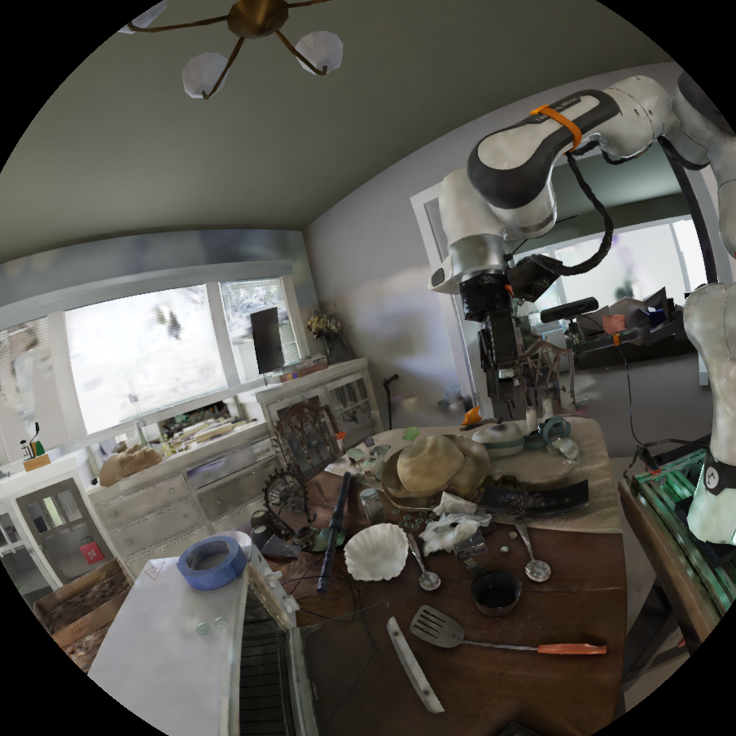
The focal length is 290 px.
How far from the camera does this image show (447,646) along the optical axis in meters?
0.28

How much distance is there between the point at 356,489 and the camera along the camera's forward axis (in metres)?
0.91

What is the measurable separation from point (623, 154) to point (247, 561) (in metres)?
0.81

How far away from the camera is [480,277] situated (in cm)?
34.3

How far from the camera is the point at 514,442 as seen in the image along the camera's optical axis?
0.81 m

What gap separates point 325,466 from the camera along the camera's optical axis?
1.77m

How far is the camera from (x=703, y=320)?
0.21m

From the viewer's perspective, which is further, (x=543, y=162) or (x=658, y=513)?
(x=658, y=513)

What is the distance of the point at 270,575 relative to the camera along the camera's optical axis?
36.7 cm

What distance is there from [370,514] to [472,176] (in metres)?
0.70

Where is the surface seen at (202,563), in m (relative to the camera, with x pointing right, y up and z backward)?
(-0.263, -0.306, -0.337)

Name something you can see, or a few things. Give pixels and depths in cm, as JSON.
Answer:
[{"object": "chair", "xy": [538, 346], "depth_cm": 162.3}, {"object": "black cup", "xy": [489, 592], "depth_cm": 37.1}, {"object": "blue tape roll", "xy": [200, 577], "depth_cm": 27.4}, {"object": "drawer", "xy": [226, 467], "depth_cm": 170.8}, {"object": "wide-brimmed hat", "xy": [423, 472], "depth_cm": 73.1}, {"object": "white fluted dish", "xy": [370, 551], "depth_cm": 56.0}]

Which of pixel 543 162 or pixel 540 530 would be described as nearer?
pixel 543 162

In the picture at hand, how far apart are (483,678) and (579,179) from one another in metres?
0.65

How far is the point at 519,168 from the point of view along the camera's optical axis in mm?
226

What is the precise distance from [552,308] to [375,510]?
0.70 metres

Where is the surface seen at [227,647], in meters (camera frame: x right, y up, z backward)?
(-0.152, -0.293, -0.182)

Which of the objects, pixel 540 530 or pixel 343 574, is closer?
pixel 540 530
